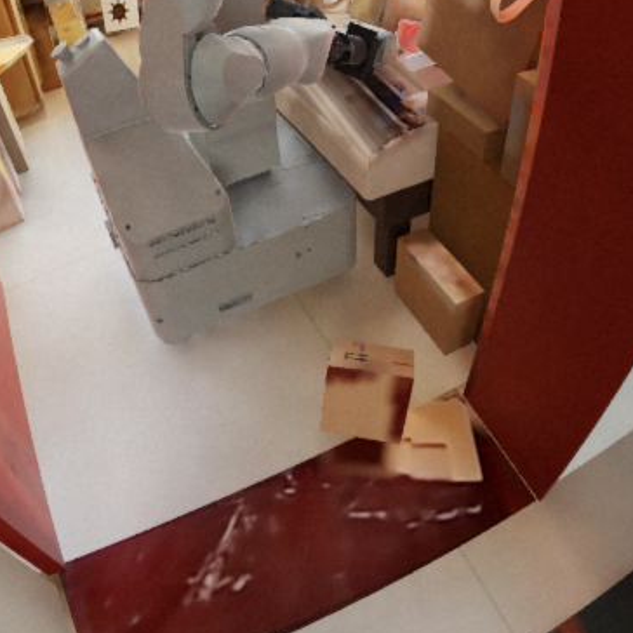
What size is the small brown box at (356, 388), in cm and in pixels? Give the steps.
Real size ≈ 15.2 cm
Endpoints: (325, 383), (410, 398)
Size in pixels = √((410 - 325)² + (398 - 383)²) = 86 px
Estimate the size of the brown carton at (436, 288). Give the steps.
Real size ≈ 25.5 cm
Endpoints: (398, 239), (472, 334)
Size in pixels = √((472 - 398)² + (334 - 239)²) = 120 px
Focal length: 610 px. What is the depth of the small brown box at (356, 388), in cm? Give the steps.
Depth = focal length · real size / size in pixels = 610 · 15.2 / 86 = 107.8 cm
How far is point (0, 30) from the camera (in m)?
1.748
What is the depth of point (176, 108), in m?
0.618
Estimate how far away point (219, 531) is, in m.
1.077
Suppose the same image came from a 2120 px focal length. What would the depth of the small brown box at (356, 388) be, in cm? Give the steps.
Depth = focal length · real size / size in pixels = 2120 · 15.2 / 86 = 374.7 cm
